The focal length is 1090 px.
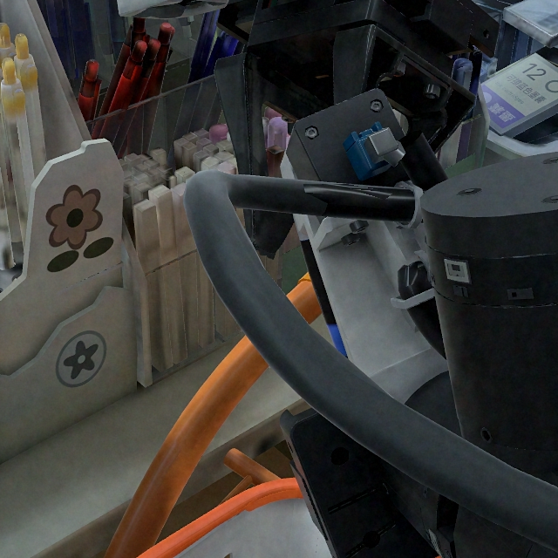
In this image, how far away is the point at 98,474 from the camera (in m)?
0.64

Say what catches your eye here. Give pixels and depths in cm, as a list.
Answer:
- yellow topped ballpoint [20,137]: 59.6 cm
- orange cart [138,540]: 58.5 cm

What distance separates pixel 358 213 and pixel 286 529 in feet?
1.14

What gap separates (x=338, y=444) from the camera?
1.096ft

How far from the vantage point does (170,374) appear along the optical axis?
70.3 cm

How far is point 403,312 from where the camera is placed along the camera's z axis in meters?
0.33

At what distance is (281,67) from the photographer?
442 mm

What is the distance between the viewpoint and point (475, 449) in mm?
176

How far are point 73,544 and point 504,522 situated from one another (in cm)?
47.1

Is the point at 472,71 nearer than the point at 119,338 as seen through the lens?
No

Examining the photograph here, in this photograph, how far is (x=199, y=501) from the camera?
40.81 inches

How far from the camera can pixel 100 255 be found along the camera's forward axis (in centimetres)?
62.6

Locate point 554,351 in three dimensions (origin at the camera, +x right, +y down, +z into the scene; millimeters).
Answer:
(57, 15, 226)

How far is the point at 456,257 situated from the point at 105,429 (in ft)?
1.53

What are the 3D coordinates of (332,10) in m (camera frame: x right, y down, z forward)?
(0.020, -0.098, 0.398)

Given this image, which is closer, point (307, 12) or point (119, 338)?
point (307, 12)

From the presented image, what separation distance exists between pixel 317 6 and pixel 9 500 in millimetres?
353

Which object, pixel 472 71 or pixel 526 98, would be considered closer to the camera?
pixel 472 71
